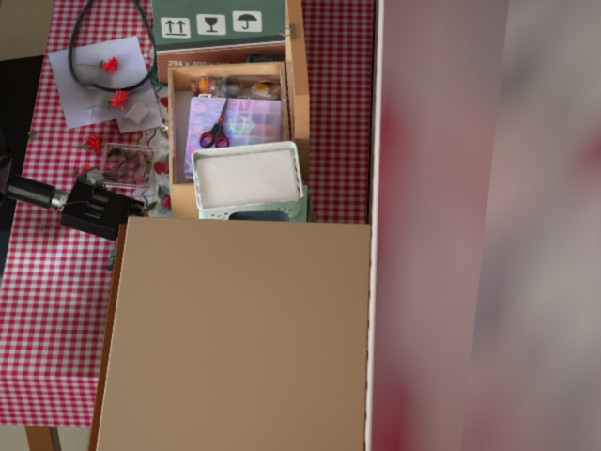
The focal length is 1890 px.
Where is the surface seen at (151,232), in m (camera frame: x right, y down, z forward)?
(-0.266, 0.013, 3.385)

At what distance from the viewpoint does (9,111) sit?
15.692ft

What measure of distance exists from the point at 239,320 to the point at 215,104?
0.944 meters

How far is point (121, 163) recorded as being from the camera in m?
4.178

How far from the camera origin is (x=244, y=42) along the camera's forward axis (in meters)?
4.227

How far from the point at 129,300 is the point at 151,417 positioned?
250 mm

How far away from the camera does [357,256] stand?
10.979ft

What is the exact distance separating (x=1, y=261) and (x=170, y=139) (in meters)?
0.858

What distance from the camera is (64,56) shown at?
173.02 inches

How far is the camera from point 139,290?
3301mm

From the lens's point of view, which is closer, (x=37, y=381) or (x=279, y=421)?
(x=279, y=421)

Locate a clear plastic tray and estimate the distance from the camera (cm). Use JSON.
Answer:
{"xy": [135, 149], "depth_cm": 420.8}

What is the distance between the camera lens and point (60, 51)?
14.457 feet

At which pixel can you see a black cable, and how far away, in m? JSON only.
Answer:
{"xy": [70, 57], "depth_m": 4.382}

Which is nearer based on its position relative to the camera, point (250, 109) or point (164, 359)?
point (164, 359)

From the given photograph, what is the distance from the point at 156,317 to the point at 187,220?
0.221 meters

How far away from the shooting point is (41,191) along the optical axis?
390.7cm

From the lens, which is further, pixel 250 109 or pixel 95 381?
pixel 250 109

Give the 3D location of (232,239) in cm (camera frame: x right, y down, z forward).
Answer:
(-12.1, 2.4, 337.4)

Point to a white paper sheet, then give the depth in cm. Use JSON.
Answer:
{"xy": [73, 111], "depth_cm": 428.4}
